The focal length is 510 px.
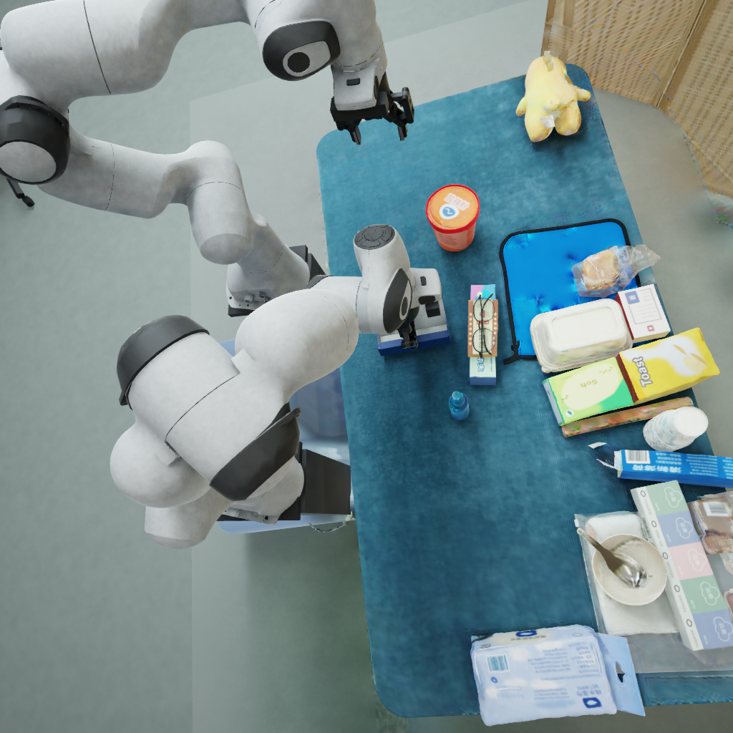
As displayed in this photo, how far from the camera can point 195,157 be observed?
91.6 centimetres

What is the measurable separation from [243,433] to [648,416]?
83.3cm

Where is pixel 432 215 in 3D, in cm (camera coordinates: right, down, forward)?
(14.6, -33.1, 111.9)

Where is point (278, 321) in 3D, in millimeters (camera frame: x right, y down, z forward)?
(-91, -47, 526)

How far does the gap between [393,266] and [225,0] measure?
0.46 m

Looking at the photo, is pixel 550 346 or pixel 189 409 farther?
pixel 550 346

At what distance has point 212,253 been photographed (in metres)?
0.92

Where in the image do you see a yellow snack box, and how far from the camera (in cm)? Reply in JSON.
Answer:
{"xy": [666, 369], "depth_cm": 96.3}

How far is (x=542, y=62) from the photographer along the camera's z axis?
119.1cm

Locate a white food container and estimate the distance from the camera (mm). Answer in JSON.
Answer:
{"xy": [590, 323], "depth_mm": 1013}

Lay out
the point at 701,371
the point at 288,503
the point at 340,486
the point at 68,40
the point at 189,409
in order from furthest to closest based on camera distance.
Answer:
the point at 340,486
the point at 288,503
the point at 701,371
the point at 68,40
the point at 189,409

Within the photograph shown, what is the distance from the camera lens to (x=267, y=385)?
534mm

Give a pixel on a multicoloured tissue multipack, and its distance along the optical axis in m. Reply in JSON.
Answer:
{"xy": [671, 516], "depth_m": 0.912}

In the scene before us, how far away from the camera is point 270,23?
0.70m

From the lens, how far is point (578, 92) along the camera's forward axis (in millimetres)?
1196

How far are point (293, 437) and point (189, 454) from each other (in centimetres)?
10.4

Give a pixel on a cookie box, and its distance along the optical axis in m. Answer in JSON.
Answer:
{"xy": [479, 373], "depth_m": 1.065}

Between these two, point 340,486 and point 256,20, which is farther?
point 340,486

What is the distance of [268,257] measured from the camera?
3.619 ft

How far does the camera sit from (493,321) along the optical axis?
1.07 m

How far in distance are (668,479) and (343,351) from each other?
0.72 meters

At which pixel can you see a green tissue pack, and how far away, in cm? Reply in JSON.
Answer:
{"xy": [603, 391], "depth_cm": 97.6}
